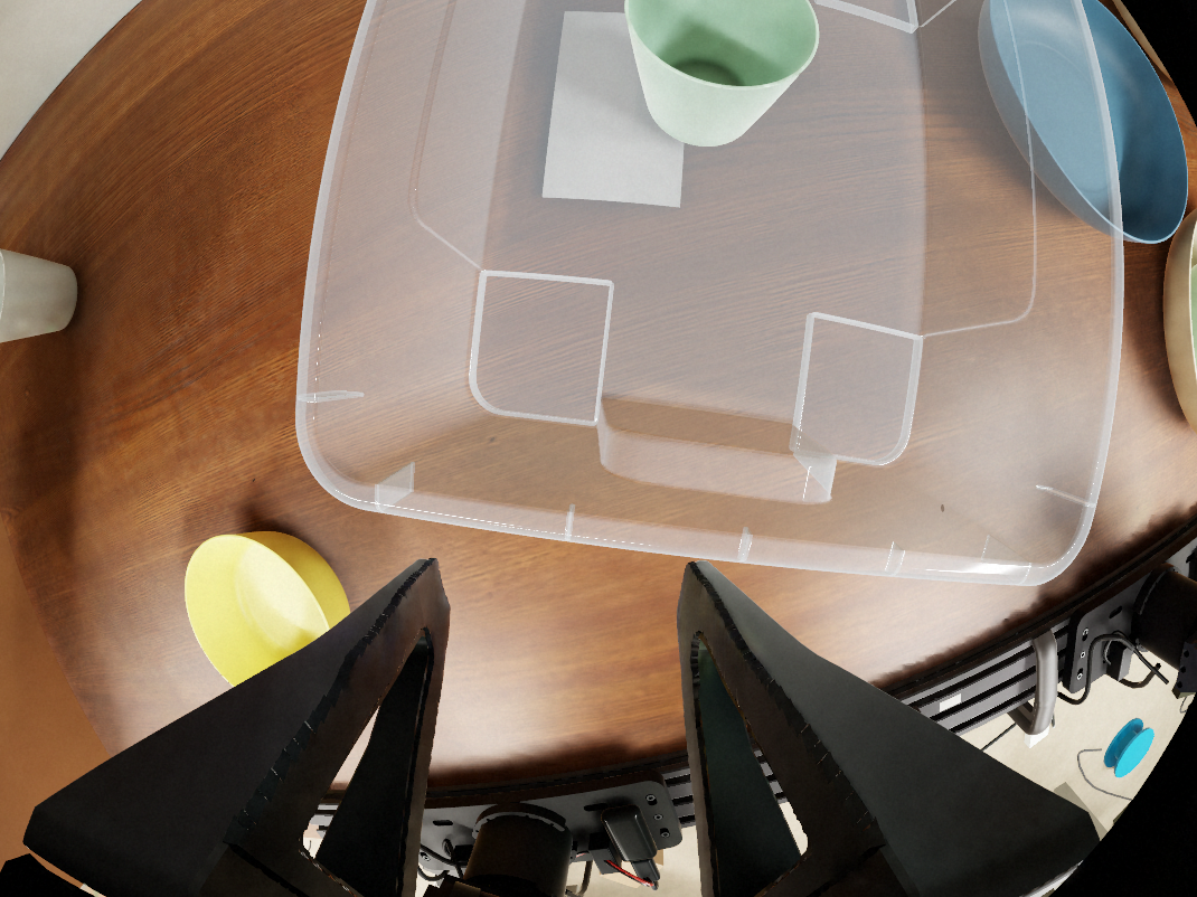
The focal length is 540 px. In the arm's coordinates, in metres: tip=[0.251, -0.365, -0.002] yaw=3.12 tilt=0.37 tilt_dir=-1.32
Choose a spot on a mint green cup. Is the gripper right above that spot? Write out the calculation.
Mint green cup: at (685, 20)
Where the gripper would land: (582, 521)
Offset right in the image ≈ 0.036 m
Offset up in the image ≈ 0.215 m
Image right, in the arm's axes = (cos(yaw), sin(yaw)) = (cos(3.12), sin(3.12)) = (-1.000, 0.022)
Image up, in the arm's axes = (-sin(yaw), cos(yaw)) = (-0.022, -1.000)
Move = offset right × image right + offset up × image up = 0.036 × (-1.000, 0.022) + 0.215 × (-0.022, -1.000) = (-0.041, -0.214) m
Goal = tip + move = (0.251, -0.365) + (-0.041, -0.214) = (0.210, -0.579) m
Distance to move = √((-0.041)² + (-0.214)²) = 0.218 m
Lined up (within 0.02 m)? 0.218 ≥ 0.02, so no
